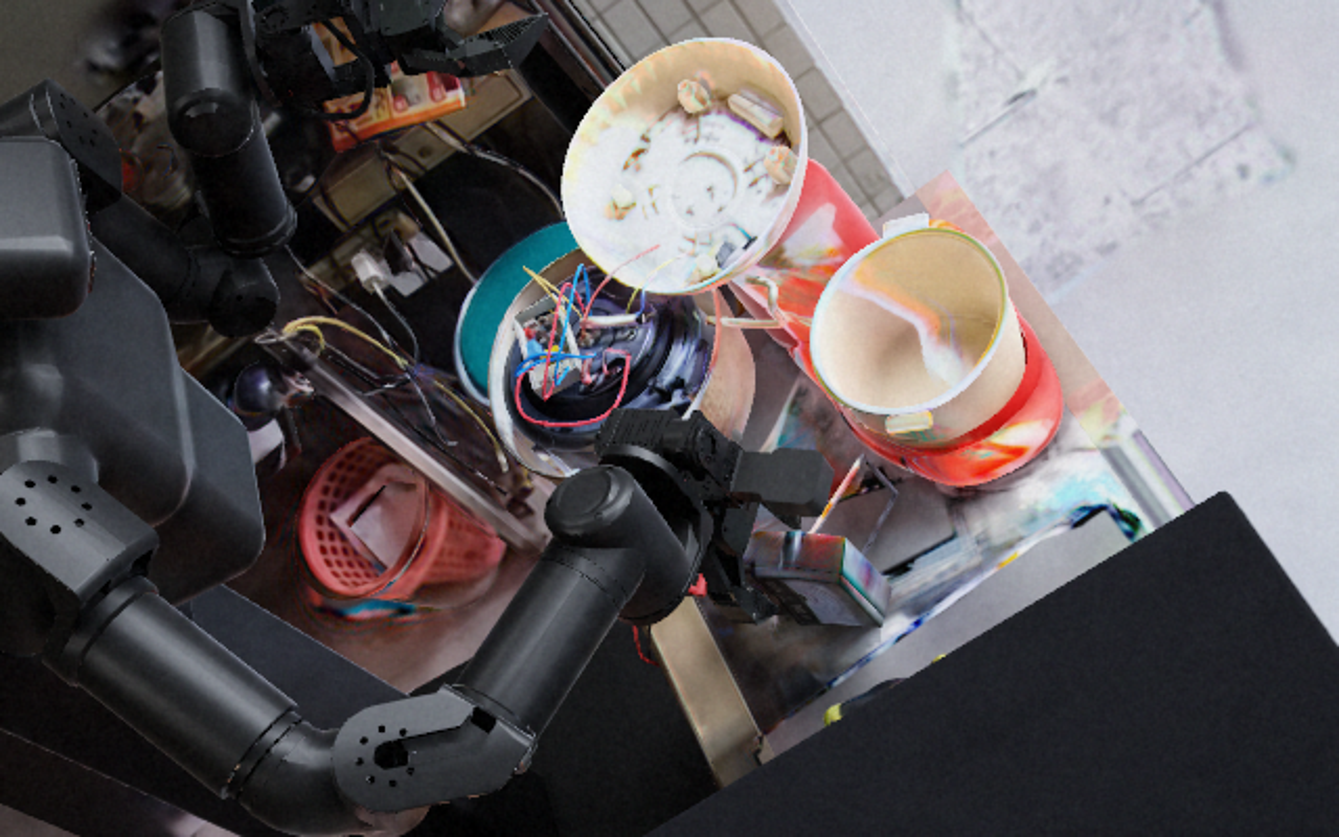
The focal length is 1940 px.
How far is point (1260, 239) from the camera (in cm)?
289.3
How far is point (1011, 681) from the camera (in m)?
1.103
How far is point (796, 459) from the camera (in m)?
1.543
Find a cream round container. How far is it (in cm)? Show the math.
Location: (940, 279)
Edges: (847, 260), (997, 410)
Apparent size = sqrt((997 - 847)**2 + (410 - 260)**2) = 212 px
Actual size ~ 20.1 cm
Distance = focal length * actual size / apparent size = 1940 * 20.1 / 212 = 183.9 cm
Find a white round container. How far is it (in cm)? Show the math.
Location: (626, 170)
Edges: (594, 263), (786, 71)
Apparent size = sqrt((786 - 594)**2 + (263 - 71)**2) = 272 px
Actual size ~ 25.7 cm
Distance = focal length * actual size / apparent size = 1940 * 25.7 / 272 = 183.3 cm
